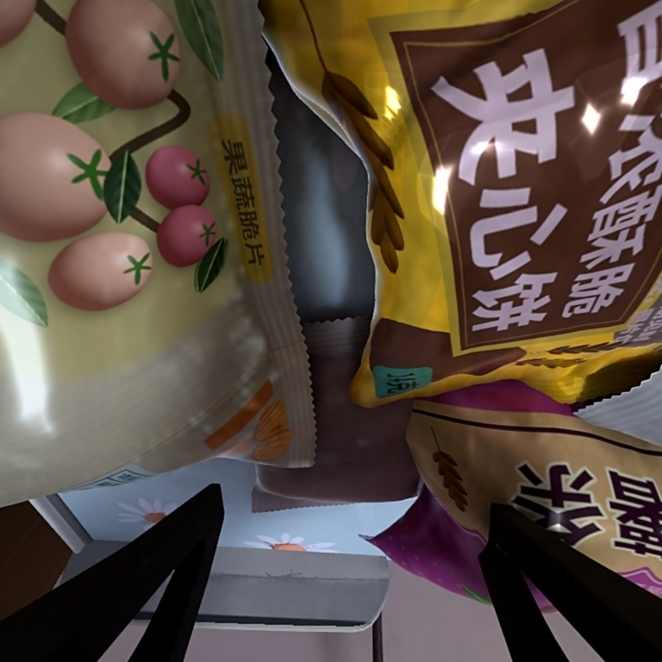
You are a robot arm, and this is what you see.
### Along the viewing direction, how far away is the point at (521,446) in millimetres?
In this image, the depth of the point at (521,446) is roughly 84 millimeters.

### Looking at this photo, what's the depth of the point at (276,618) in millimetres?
Measured from the camera, the point at (276,618) is 188 millimeters away.

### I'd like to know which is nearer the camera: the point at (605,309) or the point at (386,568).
In the depth comparison of the point at (605,309) and the point at (386,568), the closer one is the point at (605,309).

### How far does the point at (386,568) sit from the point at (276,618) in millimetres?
The distance from the point at (276,618) to the point at (386,568) is 78 millimeters.

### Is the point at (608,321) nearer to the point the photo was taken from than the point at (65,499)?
yes

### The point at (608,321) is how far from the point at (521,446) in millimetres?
The distance separating the point at (521,446) and the point at (608,321) is roughly 45 millimeters.

